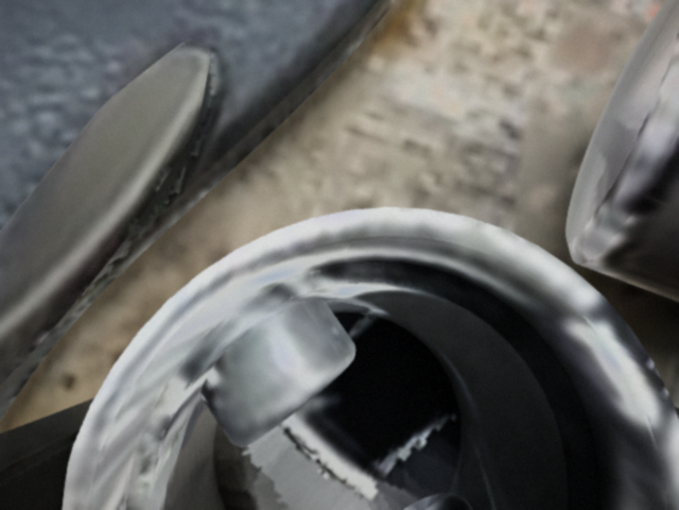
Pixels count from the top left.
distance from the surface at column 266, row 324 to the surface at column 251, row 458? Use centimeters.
That's roughly 4.4 cm.
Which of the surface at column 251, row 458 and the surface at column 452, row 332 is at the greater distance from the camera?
Looks like the surface at column 251, row 458.
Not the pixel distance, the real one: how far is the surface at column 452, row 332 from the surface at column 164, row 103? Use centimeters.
Around 5.8 cm.
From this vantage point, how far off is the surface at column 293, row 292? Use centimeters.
Its depth is about 6.2 cm.
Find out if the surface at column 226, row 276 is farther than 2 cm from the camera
yes
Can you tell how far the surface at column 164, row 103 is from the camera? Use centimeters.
Its depth is about 9.2 cm.
